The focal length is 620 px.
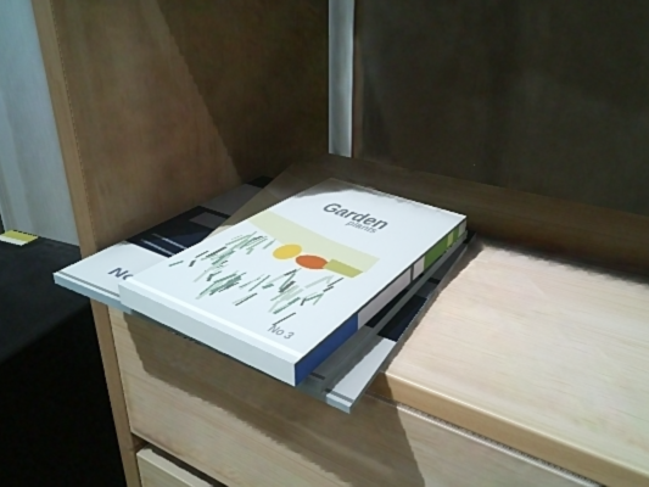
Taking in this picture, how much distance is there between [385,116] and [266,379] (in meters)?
0.388

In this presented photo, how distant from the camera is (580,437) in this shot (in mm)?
277

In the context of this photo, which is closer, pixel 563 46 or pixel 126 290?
pixel 126 290

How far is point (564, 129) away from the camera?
0.607 meters

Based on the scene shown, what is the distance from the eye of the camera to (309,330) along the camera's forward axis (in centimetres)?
30.7

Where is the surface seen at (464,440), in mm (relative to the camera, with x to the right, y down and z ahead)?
(70, 98, 305)

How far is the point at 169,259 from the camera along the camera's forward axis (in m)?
0.376

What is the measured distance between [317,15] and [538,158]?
10.28 inches

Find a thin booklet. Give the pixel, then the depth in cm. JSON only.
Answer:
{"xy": [347, 384], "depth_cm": 30.4}

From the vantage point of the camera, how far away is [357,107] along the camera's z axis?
2.191 ft

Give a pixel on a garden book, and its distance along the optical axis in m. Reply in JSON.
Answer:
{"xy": [247, 274], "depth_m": 0.359}

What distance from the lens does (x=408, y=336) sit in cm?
34.9

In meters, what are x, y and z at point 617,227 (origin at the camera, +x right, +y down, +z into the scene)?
(0.232, -0.013, 0.483)

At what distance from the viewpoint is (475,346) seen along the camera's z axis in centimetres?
34.0

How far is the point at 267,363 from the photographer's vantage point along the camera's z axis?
295mm

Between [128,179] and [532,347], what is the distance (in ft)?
0.946

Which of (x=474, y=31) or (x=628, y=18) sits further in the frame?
(x=474, y=31)

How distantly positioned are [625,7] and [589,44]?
43 millimetres

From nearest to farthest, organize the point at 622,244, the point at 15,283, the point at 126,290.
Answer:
the point at 126,290 < the point at 622,244 < the point at 15,283
